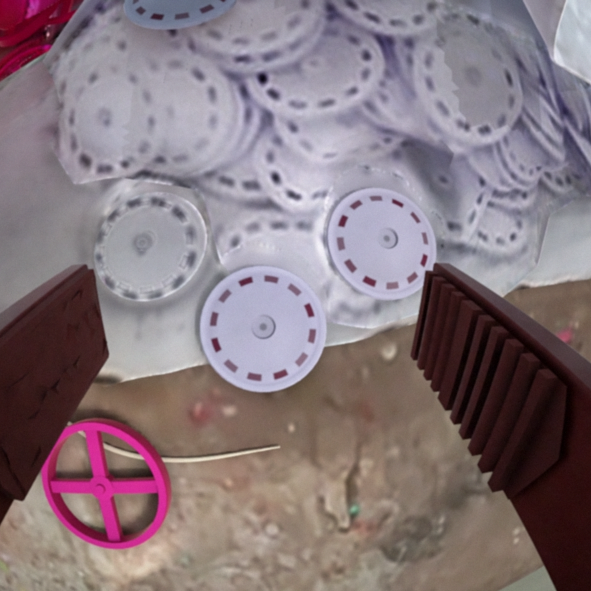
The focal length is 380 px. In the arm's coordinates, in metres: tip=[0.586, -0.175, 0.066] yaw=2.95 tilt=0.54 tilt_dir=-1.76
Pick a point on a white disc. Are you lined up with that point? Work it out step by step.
White disc: at (266, 324)
Where the gripper would land: (259, 335)
Offset right in the image ≈ 0.003 m
Offset up in the image ≈ 0.005 m
Image right, in the arm's axes = (cos(yaw), sin(yaw)) = (cos(2.95), sin(2.95)) = (-0.982, 0.190)
Image up, in the arm's axes = (-sin(yaw), cos(yaw)) = (-0.190, -0.982)
Move = offset right × image right + offset up × image up = 0.003 × (-0.982, 0.190) + 0.005 × (-0.190, -0.982) = (-0.004, -0.004) m
Goal = tip + move = (0.586, -0.175) + (-0.004, -0.004) = (0.582, -0.179) m
Distance to move = √((-0.004)² + (-0.004)²) = 0.006 m
Lined up (within 0.02 m)? 0.006 < 0.02, so yes
